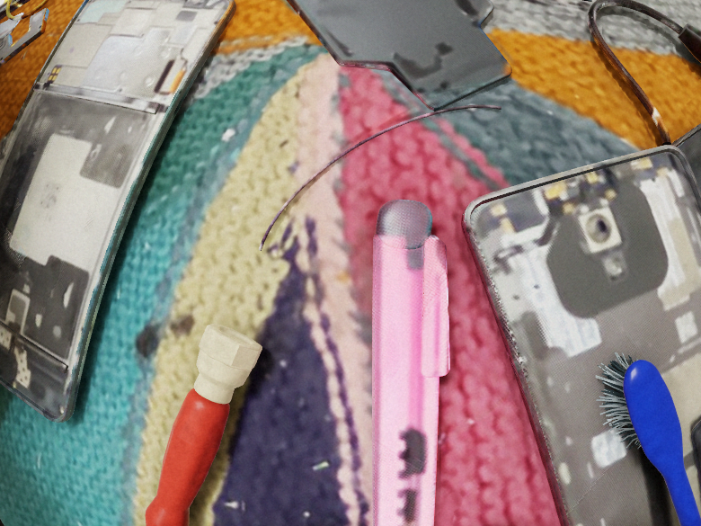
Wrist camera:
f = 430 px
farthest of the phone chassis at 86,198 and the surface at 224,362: The phone chassis at 86,198.
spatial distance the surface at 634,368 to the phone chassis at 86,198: 16 cm.
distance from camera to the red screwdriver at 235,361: 10 cm.
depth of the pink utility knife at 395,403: 10 cm.
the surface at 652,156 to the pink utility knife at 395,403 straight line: 11 cm.
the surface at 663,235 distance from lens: 10 cm.
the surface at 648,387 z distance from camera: 8 cm.
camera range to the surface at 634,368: 9 cm.
